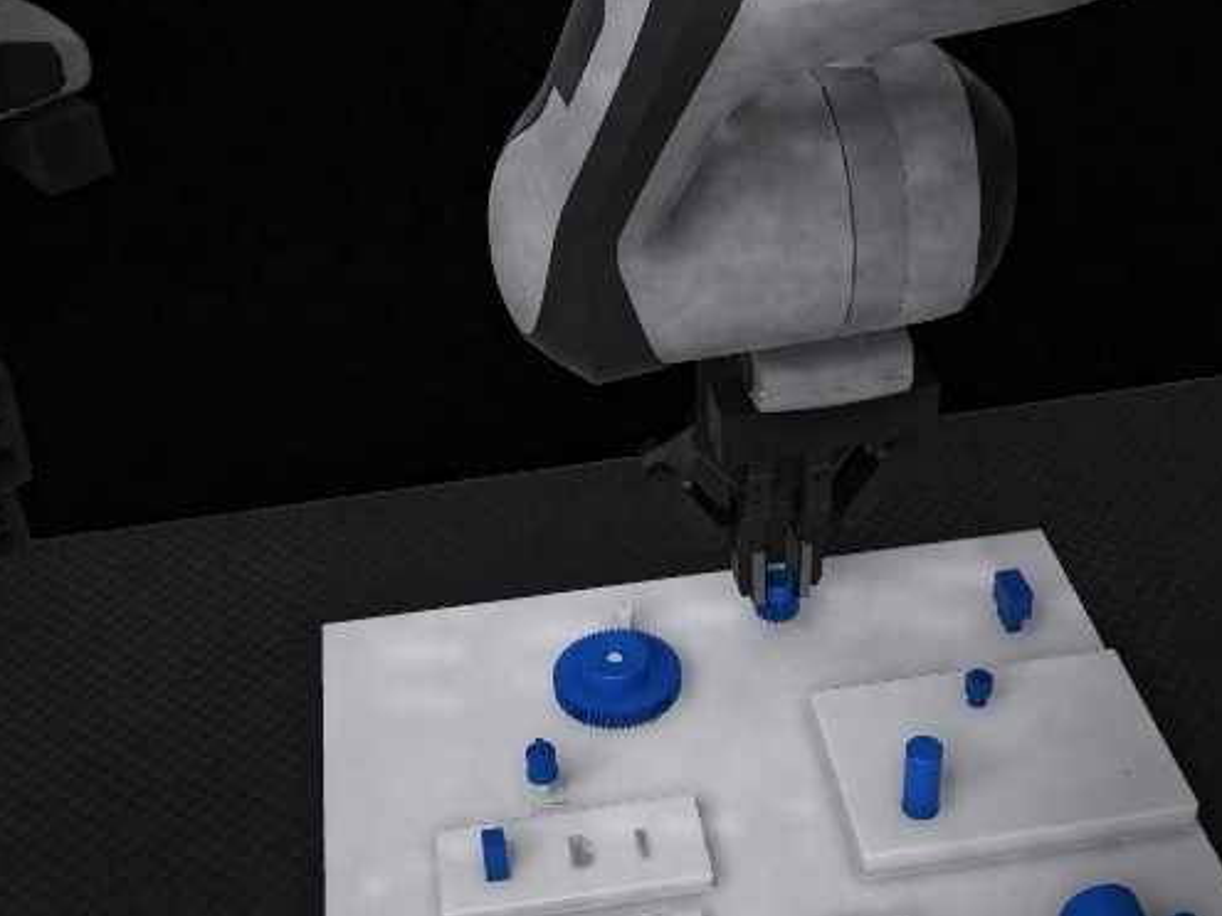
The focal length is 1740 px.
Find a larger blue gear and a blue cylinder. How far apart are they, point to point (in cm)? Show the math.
Larger blue gear: pixel (593, 677), depth ≈ 83.4 cm
Blue cylinder: pixel (924, 806), depth ≈ 75.6 cm
Difference in the image plane ≈ 15.5 cm
Depth difference = 83.4 - 75.6 = 7.8 cm
Distance = √(difference in the image plane² + depth difference²) = √(15.5² + 7.8²) = 17.4 cm
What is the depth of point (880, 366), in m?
0.67
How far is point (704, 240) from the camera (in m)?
0.56
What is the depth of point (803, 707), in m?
0.84
